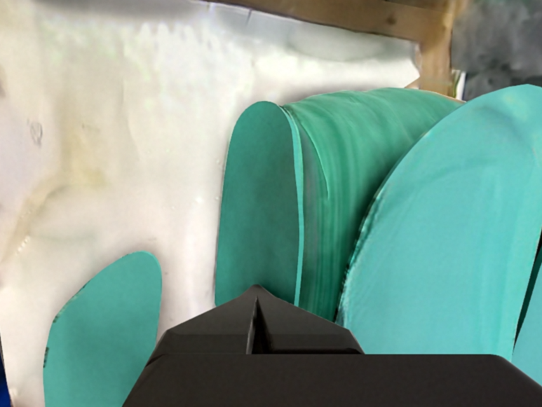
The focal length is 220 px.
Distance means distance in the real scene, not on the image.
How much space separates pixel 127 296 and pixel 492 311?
182mm

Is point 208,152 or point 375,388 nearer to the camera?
point 375,388

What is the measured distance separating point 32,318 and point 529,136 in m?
0.274

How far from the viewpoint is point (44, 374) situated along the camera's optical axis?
131 millimetres

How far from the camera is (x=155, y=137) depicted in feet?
0.418

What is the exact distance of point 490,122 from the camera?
0.261ft

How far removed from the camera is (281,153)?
0.319 ft

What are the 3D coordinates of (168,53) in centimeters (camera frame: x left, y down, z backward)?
(6.1, -8.7, -12.1)

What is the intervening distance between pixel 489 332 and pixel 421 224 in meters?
0.058

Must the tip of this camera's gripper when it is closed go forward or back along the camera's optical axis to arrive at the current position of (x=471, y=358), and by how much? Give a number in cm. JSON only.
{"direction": "back", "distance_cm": 7.6}

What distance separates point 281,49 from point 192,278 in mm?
152

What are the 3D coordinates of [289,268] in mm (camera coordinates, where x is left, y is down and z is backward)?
(-7, 27, -91)

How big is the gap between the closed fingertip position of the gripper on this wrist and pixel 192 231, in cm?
5.7

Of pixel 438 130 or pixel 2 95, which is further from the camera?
pixel 2 95

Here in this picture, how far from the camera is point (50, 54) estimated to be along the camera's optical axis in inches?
4.44

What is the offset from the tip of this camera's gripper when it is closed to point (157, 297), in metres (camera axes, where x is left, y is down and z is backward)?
(0.063, 0.008, -0.011)

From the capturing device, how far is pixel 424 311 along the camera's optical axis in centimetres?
9.1

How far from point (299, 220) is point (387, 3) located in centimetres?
13.9

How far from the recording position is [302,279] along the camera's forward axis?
0.108 m

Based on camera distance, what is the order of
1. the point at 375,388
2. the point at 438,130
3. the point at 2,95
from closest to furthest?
the point at 375,388
the point at 438,130
the point at 2,95

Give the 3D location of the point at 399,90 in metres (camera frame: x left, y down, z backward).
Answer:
(-0.062, -0.056, -0.113)

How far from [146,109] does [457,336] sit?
0.188 m

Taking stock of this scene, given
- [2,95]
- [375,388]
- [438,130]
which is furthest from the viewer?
[2,95]

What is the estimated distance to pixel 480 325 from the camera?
95mm

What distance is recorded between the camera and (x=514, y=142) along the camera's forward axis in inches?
3.23

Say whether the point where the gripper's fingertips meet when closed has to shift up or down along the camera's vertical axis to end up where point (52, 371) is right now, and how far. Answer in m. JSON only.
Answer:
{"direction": "down", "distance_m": 0.060}
